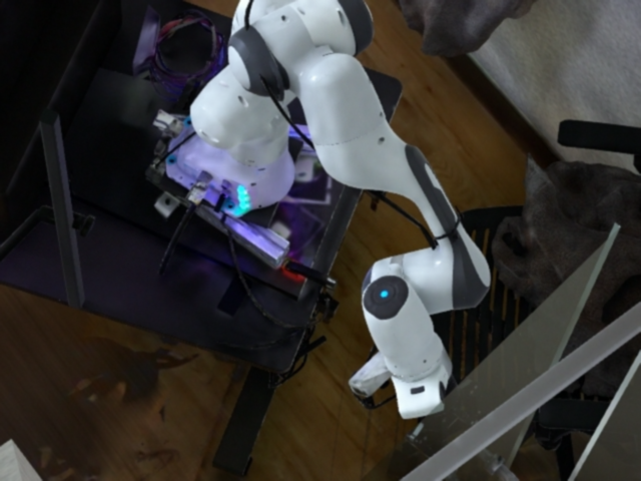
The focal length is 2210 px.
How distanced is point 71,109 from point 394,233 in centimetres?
101.9

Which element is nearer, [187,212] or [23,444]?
[187,212]

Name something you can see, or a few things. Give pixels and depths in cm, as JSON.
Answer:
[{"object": "grey towel", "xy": [574, 183], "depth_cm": 418.5}]

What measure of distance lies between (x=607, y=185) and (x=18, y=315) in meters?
1.25

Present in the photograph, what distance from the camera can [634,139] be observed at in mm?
3998

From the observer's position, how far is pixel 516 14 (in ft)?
13.61

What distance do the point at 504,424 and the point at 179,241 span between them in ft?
4.70

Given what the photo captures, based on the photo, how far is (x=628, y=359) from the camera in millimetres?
4072

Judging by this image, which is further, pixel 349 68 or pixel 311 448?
pixel 311 448

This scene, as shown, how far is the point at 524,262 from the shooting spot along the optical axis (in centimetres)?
410.0

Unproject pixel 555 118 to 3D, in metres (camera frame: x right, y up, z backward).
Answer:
(0.484, 0.251, -4.558)

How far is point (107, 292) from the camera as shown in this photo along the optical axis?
12.498 feet

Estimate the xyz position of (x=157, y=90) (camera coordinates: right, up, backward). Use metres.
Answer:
(-0.289, 0.266, -3.927)

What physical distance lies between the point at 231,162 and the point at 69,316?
38.59 inches

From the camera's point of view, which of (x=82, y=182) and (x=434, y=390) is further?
(x=82, y=182)

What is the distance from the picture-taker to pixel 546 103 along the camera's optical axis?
14.935ft

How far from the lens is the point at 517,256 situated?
4.15 m

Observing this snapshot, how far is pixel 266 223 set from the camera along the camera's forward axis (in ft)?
12.42
